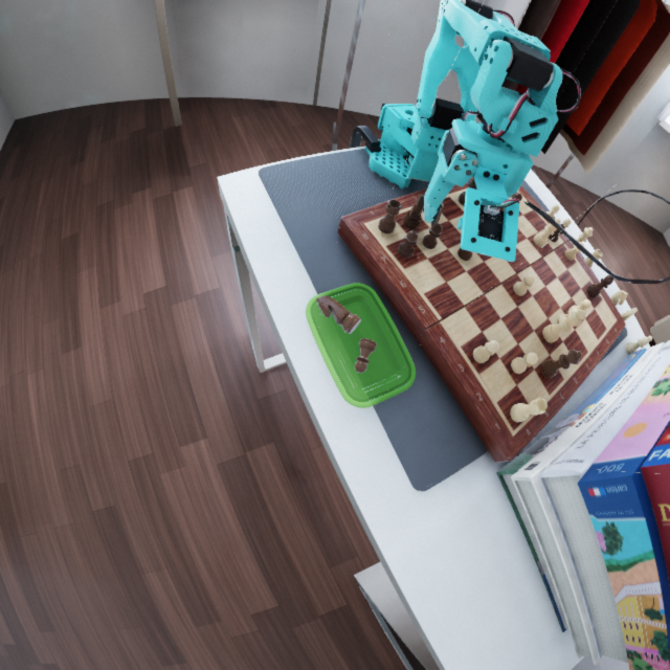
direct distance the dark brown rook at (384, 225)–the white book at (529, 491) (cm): 28.0
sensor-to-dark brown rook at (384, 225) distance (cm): 33.0
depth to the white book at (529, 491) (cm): 23.6
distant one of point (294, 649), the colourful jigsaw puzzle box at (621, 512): point (294, 649)
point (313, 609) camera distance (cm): 78.3
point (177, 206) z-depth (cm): 125.4
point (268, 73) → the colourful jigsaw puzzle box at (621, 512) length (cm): 209.0
